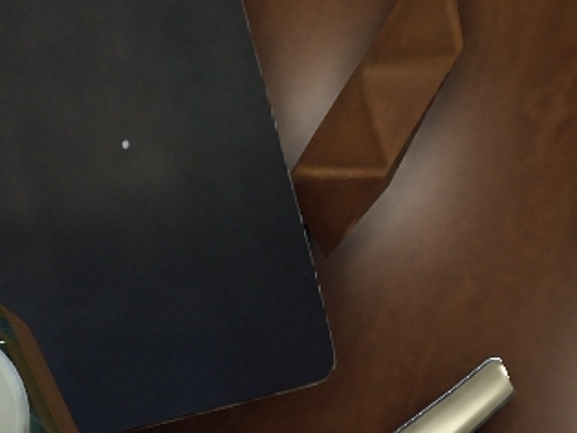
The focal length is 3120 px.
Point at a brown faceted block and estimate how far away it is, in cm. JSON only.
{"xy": [334, 191], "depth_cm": 83.0}
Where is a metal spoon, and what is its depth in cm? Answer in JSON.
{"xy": [493, 382], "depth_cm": 83.4}
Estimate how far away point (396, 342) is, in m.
0.841
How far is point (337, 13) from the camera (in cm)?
85.2
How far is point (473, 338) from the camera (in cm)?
83.9
